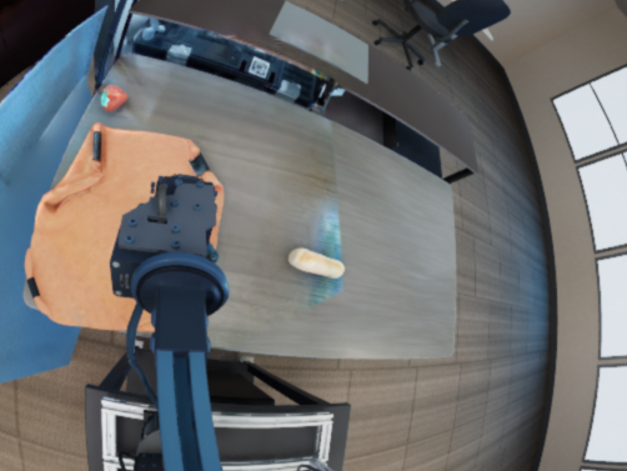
range to the bread at (320, 261): 44.3 centimeters
the bread at (320, 261) → point (451, 381) length: 180.2 centimeters
depth of point (189, 11): 35.4 centimeters
depth reading for point (281, 450): 40.8 centimeters
proximity winner point (205, 294) vs point (364, 71): point (205, 294)
